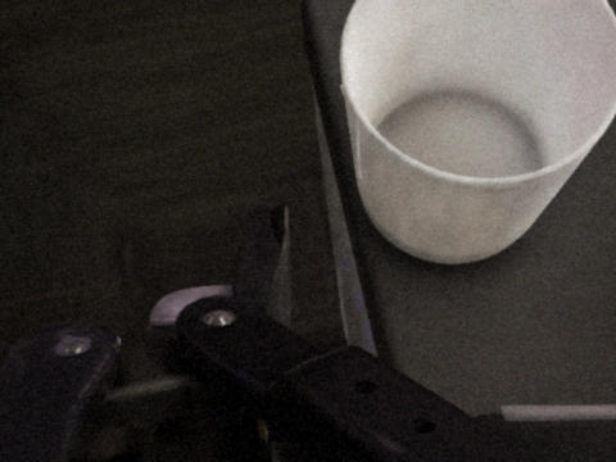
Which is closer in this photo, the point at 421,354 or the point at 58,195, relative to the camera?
the point at 421,354

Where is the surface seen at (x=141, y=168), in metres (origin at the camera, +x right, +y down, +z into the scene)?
(-0.182, -0.068, 0.939)

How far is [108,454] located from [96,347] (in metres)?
0.02

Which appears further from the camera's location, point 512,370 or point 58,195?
point 58,195

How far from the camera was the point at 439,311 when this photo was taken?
284 millimetres

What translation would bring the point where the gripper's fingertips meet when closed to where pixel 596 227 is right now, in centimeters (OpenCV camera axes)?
(5.9, 0.1, 11.8)

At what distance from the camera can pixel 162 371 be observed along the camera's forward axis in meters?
0.11

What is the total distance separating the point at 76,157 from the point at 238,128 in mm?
181

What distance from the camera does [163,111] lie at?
960 mm

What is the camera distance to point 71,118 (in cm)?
96.2

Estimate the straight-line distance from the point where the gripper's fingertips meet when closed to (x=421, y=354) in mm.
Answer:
116

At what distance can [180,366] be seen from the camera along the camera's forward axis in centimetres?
11.5

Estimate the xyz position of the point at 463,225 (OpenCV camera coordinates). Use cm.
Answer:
(4.4, -0.2, 24.2)

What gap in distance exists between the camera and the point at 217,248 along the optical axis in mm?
906

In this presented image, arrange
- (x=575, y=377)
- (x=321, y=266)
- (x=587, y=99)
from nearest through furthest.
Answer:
1. (x=587, y=99)
2. (x=575, y=377)
3. (x=321, y=266)

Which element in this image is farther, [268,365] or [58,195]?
[58,195]

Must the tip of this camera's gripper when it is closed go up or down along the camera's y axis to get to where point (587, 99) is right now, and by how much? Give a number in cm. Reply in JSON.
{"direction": "up", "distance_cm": 3.6}

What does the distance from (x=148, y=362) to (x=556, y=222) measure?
0.21 metres

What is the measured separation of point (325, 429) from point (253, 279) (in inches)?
1.66

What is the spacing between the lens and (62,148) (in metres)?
0.95

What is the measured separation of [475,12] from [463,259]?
0.263 feet

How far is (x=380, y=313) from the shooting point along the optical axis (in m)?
0.29

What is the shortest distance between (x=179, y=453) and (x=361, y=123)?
0.391 feet

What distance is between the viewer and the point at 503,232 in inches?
10.08

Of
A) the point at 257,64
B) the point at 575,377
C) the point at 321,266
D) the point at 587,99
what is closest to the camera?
the point at 587,99

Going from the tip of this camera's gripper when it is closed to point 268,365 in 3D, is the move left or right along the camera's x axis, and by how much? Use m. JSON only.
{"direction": "left", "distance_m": 0.045}

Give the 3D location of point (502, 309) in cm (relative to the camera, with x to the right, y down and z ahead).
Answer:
(6.5, 2.6, 28.3)
